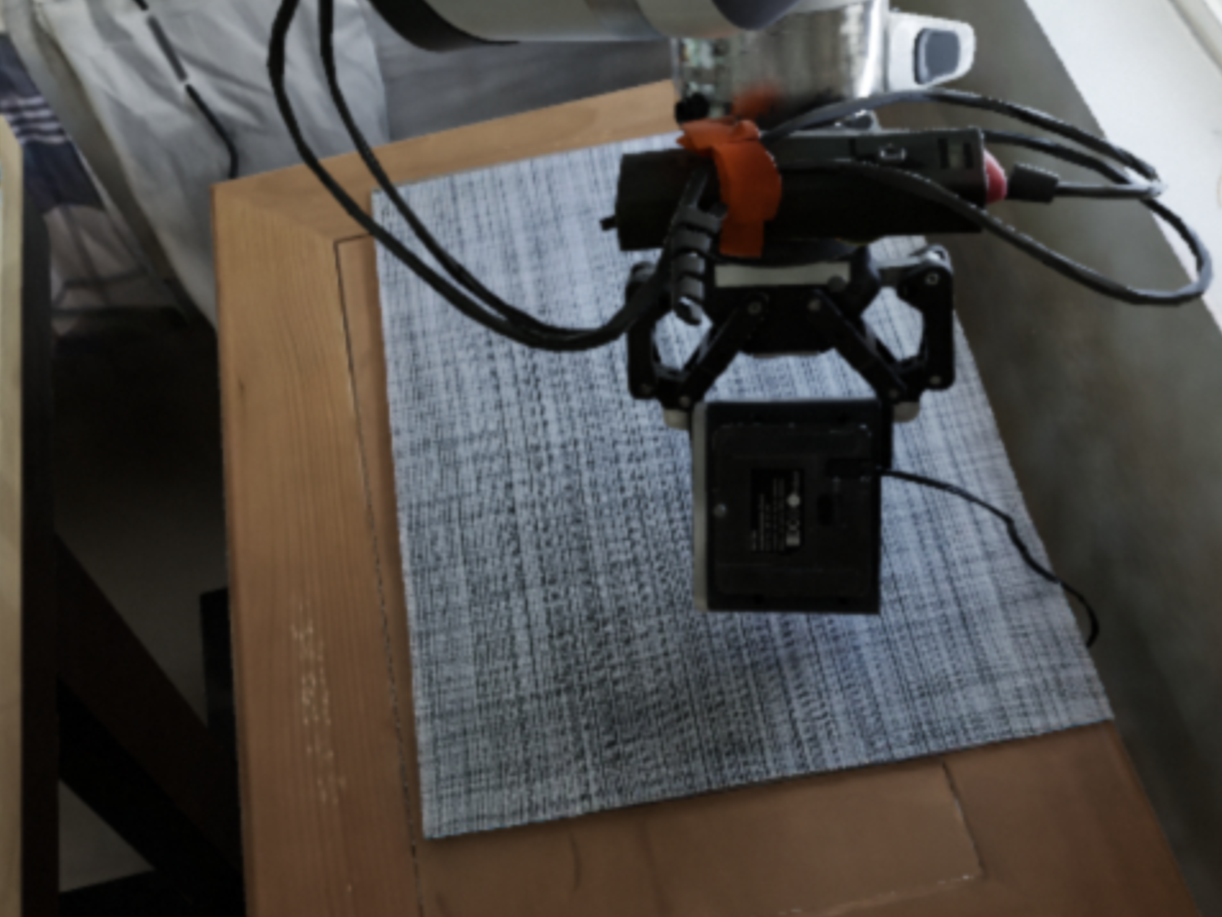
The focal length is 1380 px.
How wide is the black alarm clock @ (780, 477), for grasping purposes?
8.4 cm, roughly.
